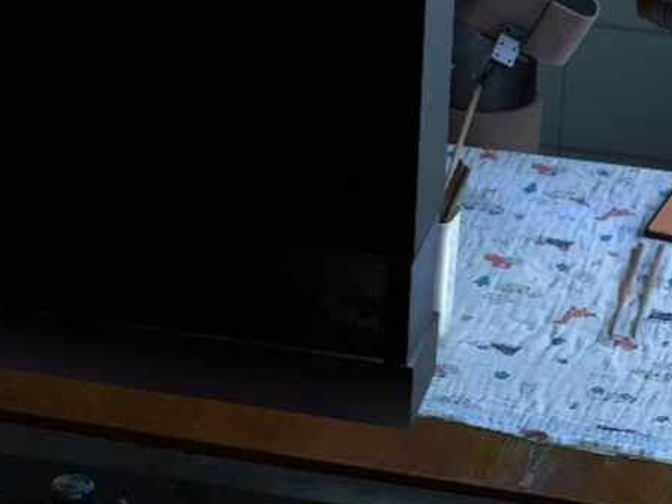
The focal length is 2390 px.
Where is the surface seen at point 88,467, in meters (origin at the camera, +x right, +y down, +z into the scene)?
(-0.244, 0.213, 2.369)

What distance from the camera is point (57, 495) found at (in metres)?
2.268

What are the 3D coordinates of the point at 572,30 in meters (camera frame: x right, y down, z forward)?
(0.270, -0.253, 2.726)

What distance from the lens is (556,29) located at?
2730mm

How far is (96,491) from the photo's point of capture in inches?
91.65

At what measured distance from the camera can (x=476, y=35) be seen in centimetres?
313.9

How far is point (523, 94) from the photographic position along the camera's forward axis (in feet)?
10.504

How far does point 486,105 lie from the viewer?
318.1 centimetres

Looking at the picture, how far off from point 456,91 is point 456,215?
0.636m

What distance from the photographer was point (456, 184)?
2.508 meters

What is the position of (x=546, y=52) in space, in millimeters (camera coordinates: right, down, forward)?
(242, -230, 2757)

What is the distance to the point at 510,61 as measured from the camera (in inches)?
107.80

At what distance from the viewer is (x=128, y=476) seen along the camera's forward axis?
7.728 feet
